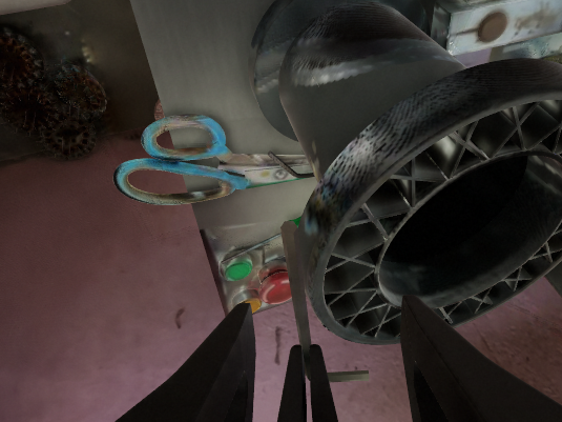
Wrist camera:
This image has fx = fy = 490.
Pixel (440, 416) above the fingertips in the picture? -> No.
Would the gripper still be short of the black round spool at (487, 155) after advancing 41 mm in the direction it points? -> Yes.
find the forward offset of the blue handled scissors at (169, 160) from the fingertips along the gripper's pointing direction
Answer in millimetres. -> 229 mm.
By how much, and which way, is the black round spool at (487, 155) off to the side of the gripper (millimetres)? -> Right 65 mm.
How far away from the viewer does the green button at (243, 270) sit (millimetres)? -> 446 mm.
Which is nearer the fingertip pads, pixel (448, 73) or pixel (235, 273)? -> Pixel (448, 73).
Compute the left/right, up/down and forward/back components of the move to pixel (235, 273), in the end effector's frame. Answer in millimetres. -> Left 71 mm, then down 195 mm, then forward 274 mm.
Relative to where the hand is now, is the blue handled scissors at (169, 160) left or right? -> Left.
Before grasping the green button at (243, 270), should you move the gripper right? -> No.
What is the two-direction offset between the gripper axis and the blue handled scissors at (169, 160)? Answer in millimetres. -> Left 101 mm, then down 63 mm.
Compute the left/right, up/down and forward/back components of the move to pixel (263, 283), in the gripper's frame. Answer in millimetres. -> Left 48 mm, then down 210 mm, then forward 277 mm.
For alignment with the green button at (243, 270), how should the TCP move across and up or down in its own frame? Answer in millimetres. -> Left 65 mm, then down 195 mm.
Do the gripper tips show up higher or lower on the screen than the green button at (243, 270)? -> Lower.
